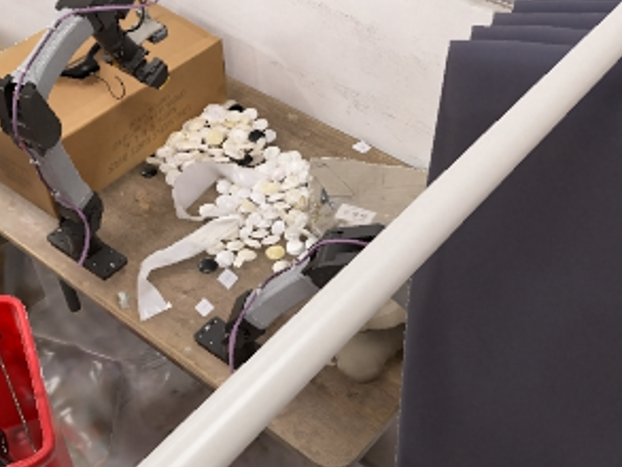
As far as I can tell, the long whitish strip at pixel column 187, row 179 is 1.97 m from the camera.
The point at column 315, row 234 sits 1.87 m from the camera.
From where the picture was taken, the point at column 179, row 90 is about 2.05 m away.
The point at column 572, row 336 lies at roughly 0.80 m from the camera.
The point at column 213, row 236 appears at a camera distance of 1.86 m.
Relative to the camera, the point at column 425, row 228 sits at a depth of 0.33 m.
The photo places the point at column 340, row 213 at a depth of 1.90 m.
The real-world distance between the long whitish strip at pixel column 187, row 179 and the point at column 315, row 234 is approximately 0.34 m.
